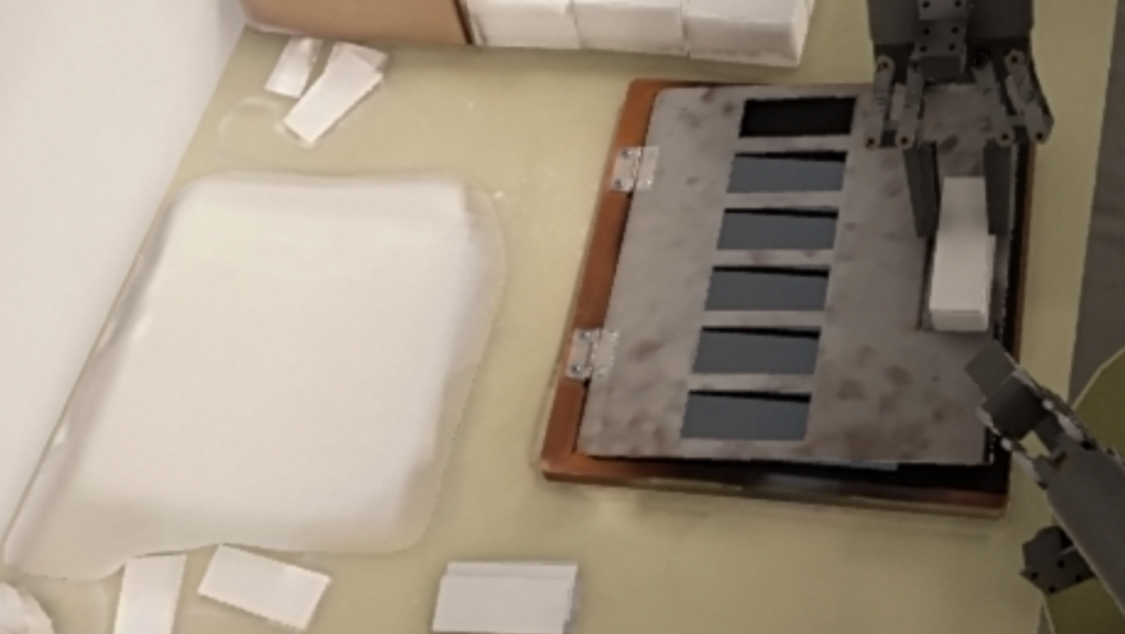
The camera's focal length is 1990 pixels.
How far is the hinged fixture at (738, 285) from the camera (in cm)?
123.4
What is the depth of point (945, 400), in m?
1.132
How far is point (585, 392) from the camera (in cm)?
119.7
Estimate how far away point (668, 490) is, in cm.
116.1
